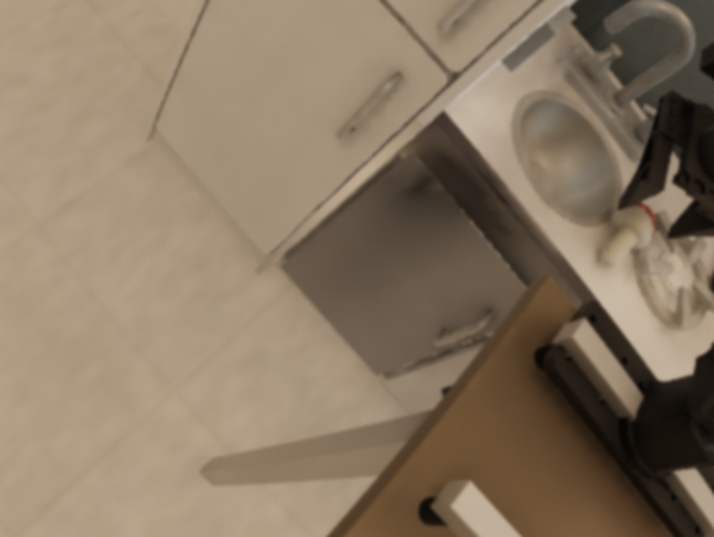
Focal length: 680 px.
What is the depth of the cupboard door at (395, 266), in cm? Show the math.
Physical span ~ 20.9 cm
Opposite edges: (346, 209), (463, 343)
Span in pixels = sqrt((463 - 346)**2 + (343 - 209)**2) = 178 px
Distance from the camera = focal length * physical span / span in pixels = 680 * 20.9 / 178 = 79.8 cm
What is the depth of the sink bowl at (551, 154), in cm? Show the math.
Physical span ~ 16.2 cm
Opposite edges: (525, 95), (609, 221)
Span in pixels = sqrt((609 - 525)**2 + (221 - 95)**2) = 151 px
Distance from the camera = focal length * physical span / span in pixels = 680 * 16.2 / 151 = 73.0 cm
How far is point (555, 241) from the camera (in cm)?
64.0
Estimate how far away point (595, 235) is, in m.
0.67
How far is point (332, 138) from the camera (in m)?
0.74
